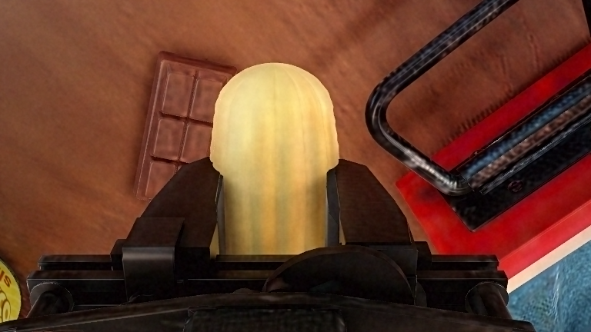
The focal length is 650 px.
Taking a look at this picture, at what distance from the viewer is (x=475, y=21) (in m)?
0.237

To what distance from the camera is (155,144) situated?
0.276 m

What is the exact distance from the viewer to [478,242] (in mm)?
242

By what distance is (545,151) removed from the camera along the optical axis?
0.828 feet

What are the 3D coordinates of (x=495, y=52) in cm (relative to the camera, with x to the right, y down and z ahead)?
(8.8, -5.0, 28.8)

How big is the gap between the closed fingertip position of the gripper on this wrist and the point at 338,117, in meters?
0.119

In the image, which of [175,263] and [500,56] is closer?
[175,263]

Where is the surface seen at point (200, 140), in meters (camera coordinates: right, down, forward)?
(-0.040, -0.011, 0.277)

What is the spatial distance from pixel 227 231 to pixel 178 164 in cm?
11.9

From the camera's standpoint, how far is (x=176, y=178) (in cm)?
16.2

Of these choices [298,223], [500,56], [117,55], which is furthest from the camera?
[500,56]

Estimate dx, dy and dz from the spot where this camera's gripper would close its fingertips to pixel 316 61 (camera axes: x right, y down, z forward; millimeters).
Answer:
(15, -53, 100)

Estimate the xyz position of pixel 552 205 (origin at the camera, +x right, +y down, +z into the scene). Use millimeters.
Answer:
(91, 14, 232)

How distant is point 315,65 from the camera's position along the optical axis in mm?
281

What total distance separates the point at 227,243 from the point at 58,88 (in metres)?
0.139

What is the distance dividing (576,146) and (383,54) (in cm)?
8.7

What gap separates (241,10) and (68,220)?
0.124 metres

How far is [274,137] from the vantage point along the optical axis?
15.8cm

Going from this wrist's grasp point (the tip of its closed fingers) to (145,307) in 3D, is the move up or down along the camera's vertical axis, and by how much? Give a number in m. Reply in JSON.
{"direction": "down", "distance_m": 0.018}

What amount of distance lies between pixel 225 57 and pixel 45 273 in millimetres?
155

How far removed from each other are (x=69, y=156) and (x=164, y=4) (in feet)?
0.259

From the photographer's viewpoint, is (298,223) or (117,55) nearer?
(298,223)

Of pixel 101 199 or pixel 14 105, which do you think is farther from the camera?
pixel 101 199

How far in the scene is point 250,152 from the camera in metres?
0.160

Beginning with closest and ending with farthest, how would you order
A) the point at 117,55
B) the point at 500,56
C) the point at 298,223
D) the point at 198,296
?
the point at 198,296, the point at 298,223, the point at 117,55, the point at 500,56

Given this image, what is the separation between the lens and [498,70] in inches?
11.49

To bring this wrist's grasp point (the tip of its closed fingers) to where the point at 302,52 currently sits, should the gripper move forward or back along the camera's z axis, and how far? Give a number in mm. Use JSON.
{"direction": "forward", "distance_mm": 98}
